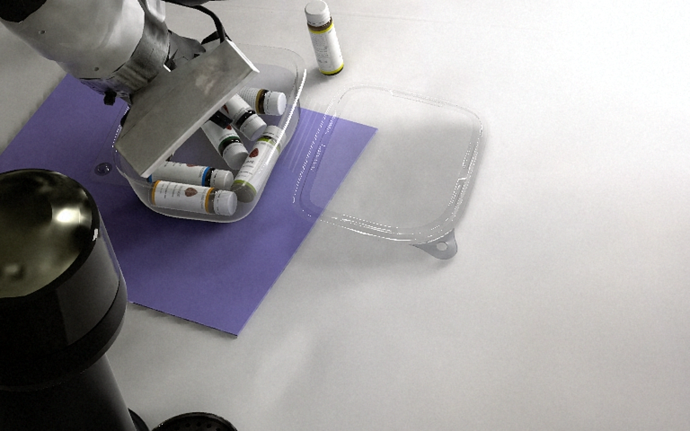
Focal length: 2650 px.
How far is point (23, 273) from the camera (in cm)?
193.8
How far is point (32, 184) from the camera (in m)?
1.99
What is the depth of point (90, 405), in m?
2.08
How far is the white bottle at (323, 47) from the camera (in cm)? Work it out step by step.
Real size: about 2.4 cm
Edges: (313, 50), (338, 43)
Apparent size = sqrt((338 - 313)^2 + (50 - 43)^2) = 26 px
Depth = focal length * real size / apparent size = 2650 * 2.4 / 26 = 244.6 cm
